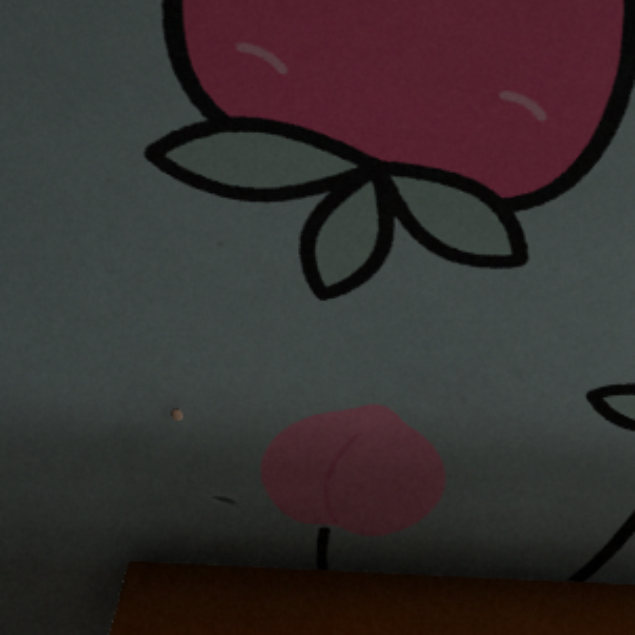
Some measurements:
**Question:** Quick check: how far is the surface at [106, 194] from the surface at [219, 316]? No need to be exact.
**Answer:** I'd say 1 inch.

**Question:** What's nearer the camera in this picture, the surface at [183, 104] or the surface at [434, 625]?
**Answer:** That's the surface at [183, 104].

**Question:** I want to know how far the surface at [219, 316] is from the camera. No need to be exact.
**Answer:** The camera is 8 inches from the surface at [219, 316].

